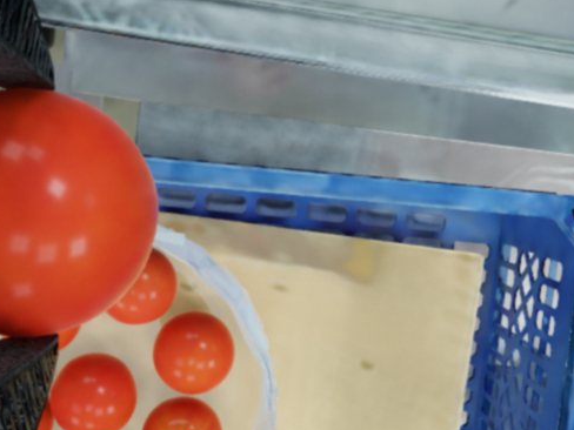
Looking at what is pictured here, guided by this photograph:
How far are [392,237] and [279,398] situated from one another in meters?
0.155

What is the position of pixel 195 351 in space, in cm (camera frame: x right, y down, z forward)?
(-6.3, 9.5, 48.3)

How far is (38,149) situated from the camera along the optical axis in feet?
0.528

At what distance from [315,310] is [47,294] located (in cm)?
39.1

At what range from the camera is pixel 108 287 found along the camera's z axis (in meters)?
0.174

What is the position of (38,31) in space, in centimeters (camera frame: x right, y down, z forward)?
(-6.1, -4.5, 17.2)

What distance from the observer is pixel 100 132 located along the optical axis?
0.570 ft

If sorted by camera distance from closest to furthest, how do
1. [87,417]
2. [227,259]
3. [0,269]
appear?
1. [0,269]
2. [87,417]
3. [227,259]

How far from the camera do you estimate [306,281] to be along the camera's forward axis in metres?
0.540

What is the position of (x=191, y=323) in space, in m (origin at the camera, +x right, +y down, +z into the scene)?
(-0.068, 0.077, 0.492)

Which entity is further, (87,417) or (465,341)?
(465,341)

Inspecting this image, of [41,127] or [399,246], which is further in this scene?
[399,246]

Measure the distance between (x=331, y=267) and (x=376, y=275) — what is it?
0.036m

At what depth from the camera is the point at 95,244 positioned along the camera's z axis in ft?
0.541

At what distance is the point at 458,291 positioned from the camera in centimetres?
54.7

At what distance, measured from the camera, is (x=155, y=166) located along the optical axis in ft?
1.250

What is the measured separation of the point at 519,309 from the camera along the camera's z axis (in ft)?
1.628

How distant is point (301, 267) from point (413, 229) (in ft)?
0.305

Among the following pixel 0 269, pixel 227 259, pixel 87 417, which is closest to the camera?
pixel 0 269

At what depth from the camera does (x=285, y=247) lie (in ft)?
1.761

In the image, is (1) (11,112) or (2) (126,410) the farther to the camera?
(2) (126,410)

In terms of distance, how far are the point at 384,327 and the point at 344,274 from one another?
0.174 ft

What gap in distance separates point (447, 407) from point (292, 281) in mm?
161
